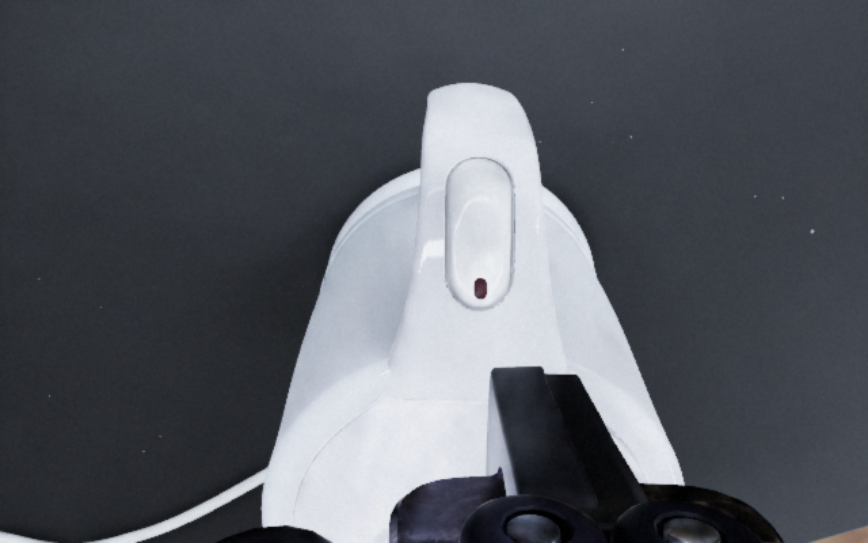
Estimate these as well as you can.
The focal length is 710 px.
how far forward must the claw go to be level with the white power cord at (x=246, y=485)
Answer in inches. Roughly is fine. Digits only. 11
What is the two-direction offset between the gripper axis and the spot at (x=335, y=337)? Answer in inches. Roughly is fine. 2 left and 1 down
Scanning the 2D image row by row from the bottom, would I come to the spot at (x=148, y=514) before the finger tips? yes
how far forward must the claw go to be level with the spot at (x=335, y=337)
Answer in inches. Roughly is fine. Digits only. 5
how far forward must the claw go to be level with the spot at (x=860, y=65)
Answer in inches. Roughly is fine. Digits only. 10
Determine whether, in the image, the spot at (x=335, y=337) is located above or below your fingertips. above
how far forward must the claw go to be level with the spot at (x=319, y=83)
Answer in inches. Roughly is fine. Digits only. 10
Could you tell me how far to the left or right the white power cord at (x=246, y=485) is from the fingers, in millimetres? 123 left
